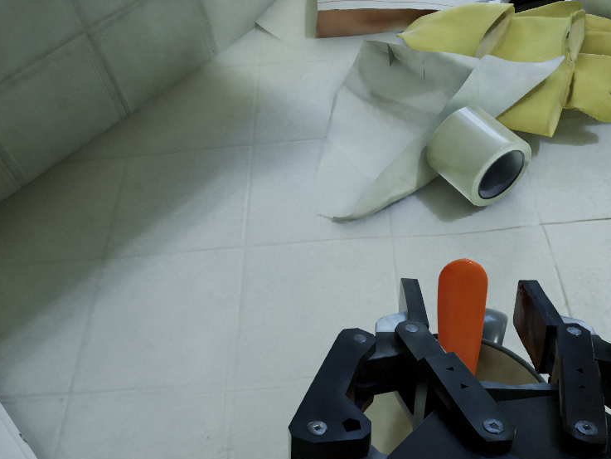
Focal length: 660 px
**Tell me how far into the scene the paper towel near (375, 128) sits, measured from the camera.
A) 1.173 m B) 0.551 m**
B)

**Camera-to-orange spoon near (458, 331) range?
A) 0.305 m B) 0.145 m**
A)

**How far back from the lens is the spot at pixel (463, 333)?
A) 0.590 m B) 2.208 m C) 1.141 m D) 0.305 m**
D)

**Is the spot at pixel (586, 56) more remote from the camera than the spot at pixel (568, 456)?
A) Yes B) No**
A)

**Please tell me the depth of the spot at pixel (115, 373) as seen from the camera.
A) 1.235 m B) 0.739 m C) 0.265 m D) 0.442 m**
D)

**What's the depth to the spot at pixel (397, 332)?
A) 0.231 m B) 0.473 m**
A)

**Report the depth value at the spot at pixel (225, 52).
A) 0.648 m B) 1.807 m C) 1.082 m**
A)

